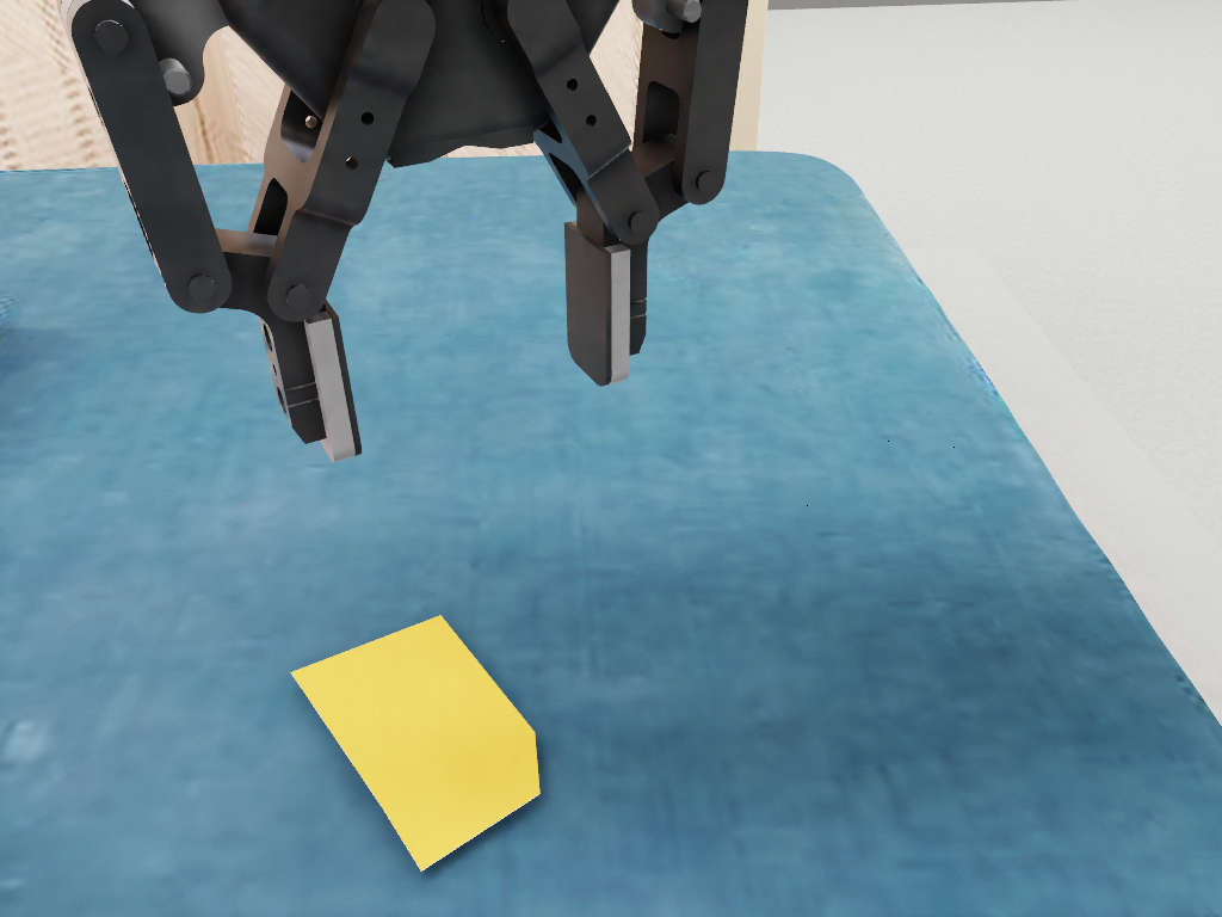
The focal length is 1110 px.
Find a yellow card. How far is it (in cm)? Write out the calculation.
Position in the image: (423, 717)
Edges: (358, 771), (494, 681)
Size in the image = sqrt((494 - 358)^2 + (771 - 681)^2) = 163 px
Physical size ≈ 4.9 cm
Depth = focal length * physical size / size in the image = 1110 * 4.9 / 163 = 33.4 cm
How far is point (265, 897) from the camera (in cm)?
28.5
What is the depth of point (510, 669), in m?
0.350
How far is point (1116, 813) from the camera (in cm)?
30.3
